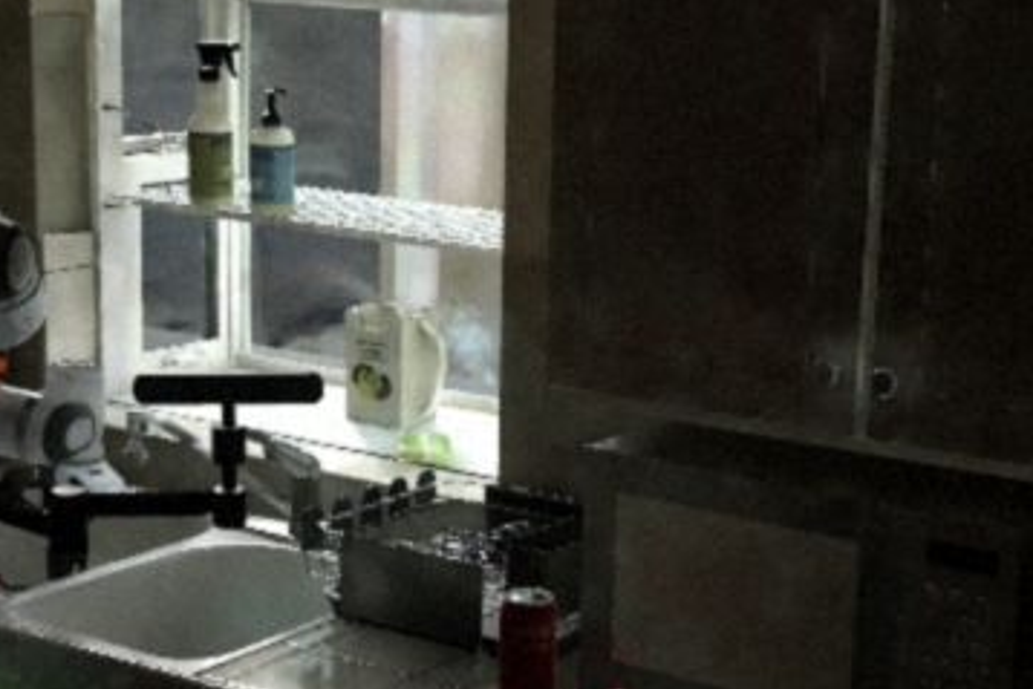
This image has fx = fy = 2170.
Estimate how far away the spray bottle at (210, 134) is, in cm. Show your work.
Physical size ≈ 18.9 cm
Opposite edges: (210, 81), (210, 207)
Size in pixels = 207 - 81 = 126 px
Distance from the camera = focal length · physical size / size in pixels = 2170 · 18.9 / 126 = 325.5 cm
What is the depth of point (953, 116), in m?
2.037
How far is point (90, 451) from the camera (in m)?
3.067
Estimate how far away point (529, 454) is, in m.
2.908
